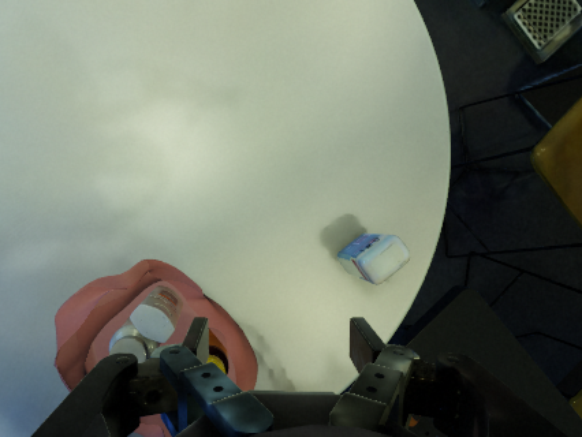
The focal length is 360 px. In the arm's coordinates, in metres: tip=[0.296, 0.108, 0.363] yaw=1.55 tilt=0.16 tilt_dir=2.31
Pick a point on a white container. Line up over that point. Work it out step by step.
White container: pixel (170, 292)
Where the gripper would land: (239, 263)
Error right in the image: about -0.092 m
Error up in the image: about -0.034 m
Image right, in the arm's axes = (cos(yaw), sin(yaw)) = (cos(1.55), sin(1.55)) = (0.021, 1.000)
Image up, in the arm's axes = (-sin(yaw), cos(yaw)) = (-1.000, 0.021)
Move = error right * image right + error up * image up = -0.092 * (0.021, 1.000) + (-0.034) * (-1.000, 0.021) = (0.032, -0.093) m
New position = tip + move = (0.296, 0.108) + (0.032, -0.093) = (0.328, 0.015) m
Distance to move = sqrt(0.032^2 + (-0.093)^2) = 0.098 m
Lined up to begin with (within 0.02 m)? 0.098 >= 0.02, so no
